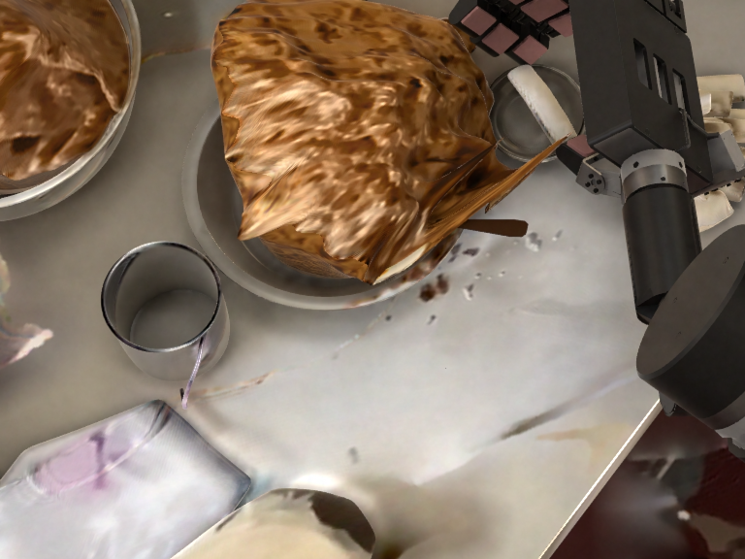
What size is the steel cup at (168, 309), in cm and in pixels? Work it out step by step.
True size ≈ 11.1 cm
Endpoints: (116, 262), (220, 356)
Size in pixels = √((220 - 116)² + (356 - 262)²) = 140 px
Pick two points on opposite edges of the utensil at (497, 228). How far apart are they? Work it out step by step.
True size ≈ 5.5 cm
Endpoints: (457, 228), (527, 228)
Size in pixels = 527 - 457 = 70 px
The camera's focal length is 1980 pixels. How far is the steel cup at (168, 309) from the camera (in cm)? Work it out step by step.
Depth = focal length · true size / size in pixels = 1980 · 11.1 / 140 = 157.0 cm
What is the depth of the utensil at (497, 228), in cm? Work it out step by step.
Depth = focal length · true size / size in pixels = 1980 · 5.5 / 70 = 155.6 cm
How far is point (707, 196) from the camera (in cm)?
155.7
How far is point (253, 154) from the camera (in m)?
1.479
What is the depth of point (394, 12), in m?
1.559
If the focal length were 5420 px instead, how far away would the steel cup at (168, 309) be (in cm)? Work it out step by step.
Depth = focal length · true size / size in pixels = 5420 · 11.1 / 140 = 429.7 cm
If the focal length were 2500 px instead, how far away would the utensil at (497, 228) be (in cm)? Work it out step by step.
Depth = focal length · true size / size in pixels = 2500 · 5.5 / 70 = 196.4 cm
